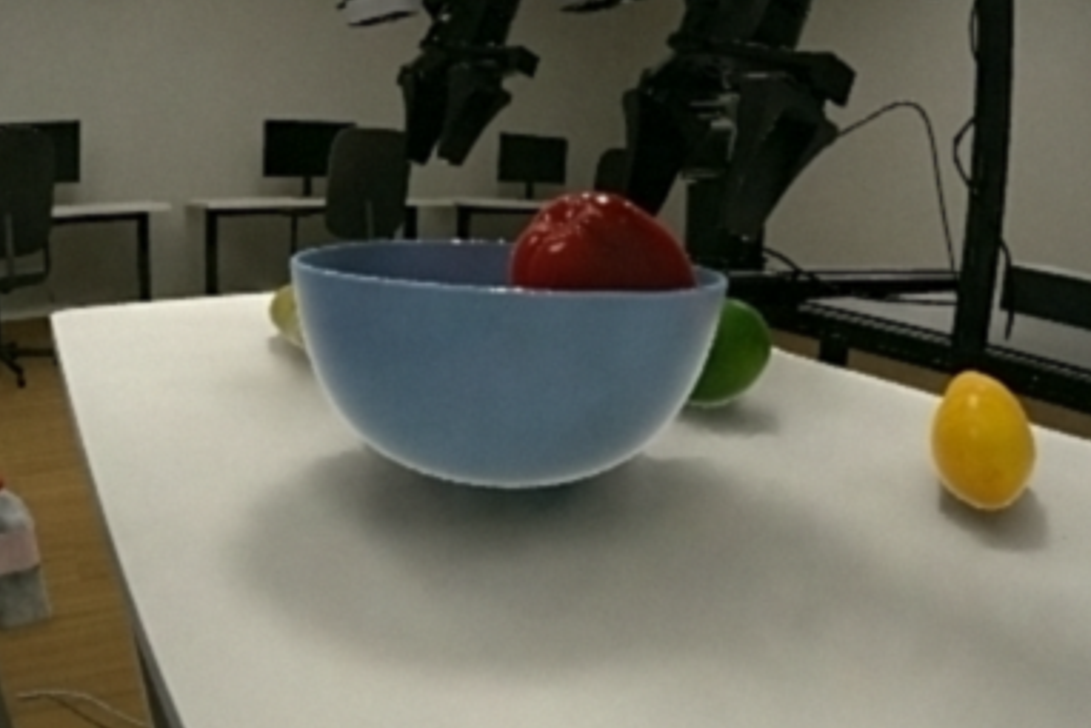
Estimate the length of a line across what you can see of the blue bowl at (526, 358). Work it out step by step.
True size ~ 15.7 cm
Opposite edges: (306, 343), (690, 390)
Apparent size = sqrt((690 - 306)**2 + (390 - 343)**2) = 387 px
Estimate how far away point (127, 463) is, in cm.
35.0
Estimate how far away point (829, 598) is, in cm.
26.0
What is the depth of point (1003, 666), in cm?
21.0
